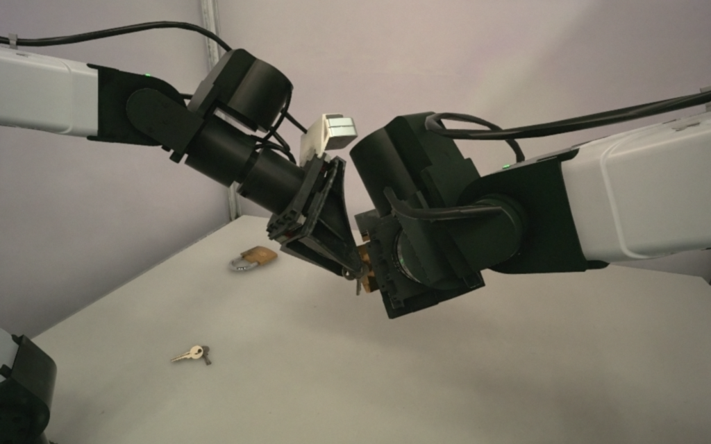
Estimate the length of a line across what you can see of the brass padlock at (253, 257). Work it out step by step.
Real size ≈ 10.0 cm
Edges: (229, 268), (271, 250)
Size in the image = √((271 - 229)² + (268 - 250)²) = 46 px
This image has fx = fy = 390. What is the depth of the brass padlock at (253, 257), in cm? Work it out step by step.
Depth = focal length × real size / size in the image = 390 × 10.0 / 46 = 84.8 cm
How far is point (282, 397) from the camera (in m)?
0.51
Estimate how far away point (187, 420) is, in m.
0.47
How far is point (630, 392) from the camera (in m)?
0.52
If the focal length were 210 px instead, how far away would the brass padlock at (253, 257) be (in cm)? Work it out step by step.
Depth = focal length × real size / size in the image = 210 × 10.0 / 46 = 45.7 cm
